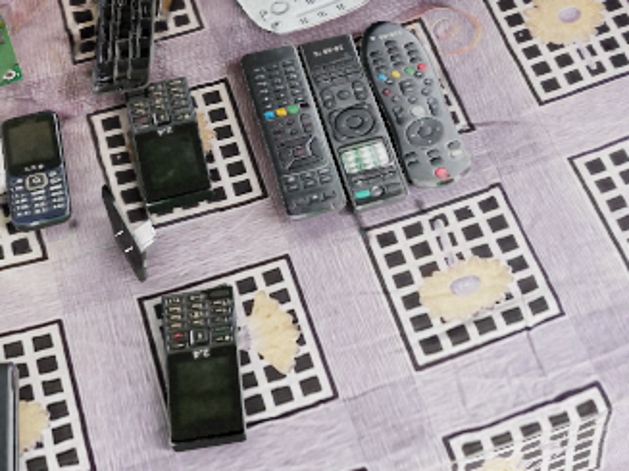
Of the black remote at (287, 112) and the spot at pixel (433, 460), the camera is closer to the spot at pixel (433, 460).
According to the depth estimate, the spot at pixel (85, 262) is 112.3cm from the camera.
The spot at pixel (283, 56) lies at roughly 120.4cm from the camera.
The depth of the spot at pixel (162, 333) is 107.5cm.
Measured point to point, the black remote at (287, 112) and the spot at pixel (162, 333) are 22.2cm apart.
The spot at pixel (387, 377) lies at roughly 103.3cm from the camera.
